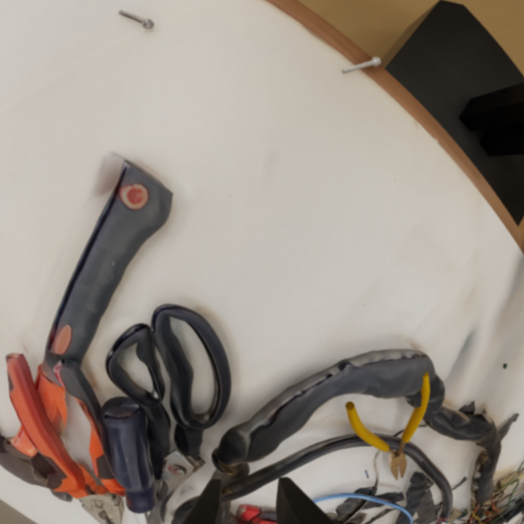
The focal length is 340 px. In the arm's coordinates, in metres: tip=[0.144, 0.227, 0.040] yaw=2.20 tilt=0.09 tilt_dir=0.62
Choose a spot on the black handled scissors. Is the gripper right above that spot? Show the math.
Black handled scissors: pixel (147, 340)
Going straight down, the gripper lands at: (240, 337)
Error right in the picture ≈ -0.054 m
Error up in the picture ≈ 0.004 m
Picture right, in the arm's axes = (cos(yaw), sin(yaw)) = (cos(2.20), sin(2.20)) = (-0.589, 0.808)
Picture up, in the arm's axes = (-sin(yaw), cos(yaw)) = (-0.808, -0.589)
Move = error right × picture right + error up × picture up = -0.054 × (-0.589, 0.808) + 0.004 × (-0.808, -0.589) = (0.029, -0.046) m
New position = tip + move = (0.144, 0.227) + (0.029, -0.046) = (0.173, 0.181) m
Distance to move = √(0.029² + (-0.046)²) = 0.054 m
Lined up (within 0.02 m)? 0.054 ≥ 0.02, so no
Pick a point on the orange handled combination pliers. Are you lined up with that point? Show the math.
Orange handled combination pliers: pixel (110, 499)
Going straight down, the gripper lands at: (240, 337)
Error right in the picture ≈ -0.107 m
Error up in the picture ≈ -0.154 m
Picture right, in the arm's axes = (cos(yaw), sin(yaw)) = (cos(2.20), sin(2.20)) = (-0.589, 0.808)
Picture up, in the arm's axes = (-sin(yaw), cos(yaw)) = (-0.808, -0.589)
Move = error right × picture right + error up × picture up = -0.107 × (-0.589, 0.808) + (-0.154) × (-0.808, -0.589) = (0.187, 0.004) m
New position = tip + move = (0.144, 0.227) + (0.187, 0.004) = (0.331, 0.231) m
Distance to move = √(0.187² + 0.004²) = 0.187 m
Lined up (within 0.02 m)? 0.187 ≥ 0.02, so no
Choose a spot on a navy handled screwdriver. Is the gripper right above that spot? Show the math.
Navy handled screwdriver: pixel (126, 458)
Going straight down, the gripper lands at: (240, 337)
Error right in the picture ≈ -0.075 m
Error up in the picture ≈ -0.077 m
Picture right, in the arm's axes = (cos(yaw), sin(yaw)) = (cos(2.20), sin(2.20)) = (-0.589, 0.808)
Picture up, in the arm's axes = (-sin(yaw), cos(yaw)) = (-0.808, -0.589)
Move = error right × picture right + error up × picture up = -0.075 × (-0.589, 0.808) + (-0.077) × (-0.808, -0.589) = (0.106, -0.015) m
New position = tip + move = (0.144, 0.227) + (0.106, -0.015) = (0.250, 0.212) m
Distance to move = √(0.106² + (-0.015)²) = 0.107 m
Lined up (within 0.02 m)? 0.107 ≥ 0.02, so no
